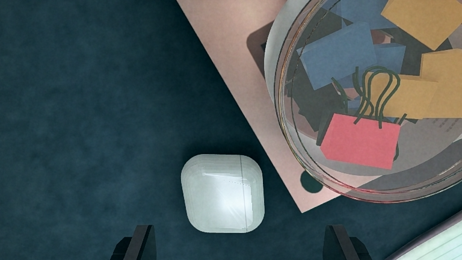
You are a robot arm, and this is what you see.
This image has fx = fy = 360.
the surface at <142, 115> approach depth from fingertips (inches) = 3.0
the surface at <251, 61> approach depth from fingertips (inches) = 2.2
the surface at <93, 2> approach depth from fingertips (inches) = 3.0
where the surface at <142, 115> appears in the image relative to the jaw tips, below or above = above
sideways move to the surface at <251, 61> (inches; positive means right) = 0.3
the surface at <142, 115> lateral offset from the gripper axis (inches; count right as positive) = -2.3
